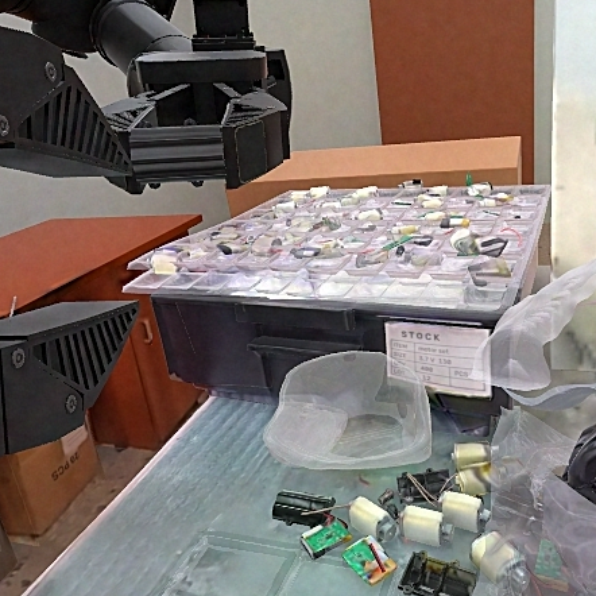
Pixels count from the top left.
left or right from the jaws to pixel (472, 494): right
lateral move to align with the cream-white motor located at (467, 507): 158 mm to the right
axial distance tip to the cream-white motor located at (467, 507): 155 mm
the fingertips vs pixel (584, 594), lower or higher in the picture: higher
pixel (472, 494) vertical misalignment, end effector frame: 179 mm down
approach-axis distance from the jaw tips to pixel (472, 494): 188 mm
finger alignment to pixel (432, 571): 133 mm to the right / 196 mm down
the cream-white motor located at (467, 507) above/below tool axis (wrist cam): 172 mm down
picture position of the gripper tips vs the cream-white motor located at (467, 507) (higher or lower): higher
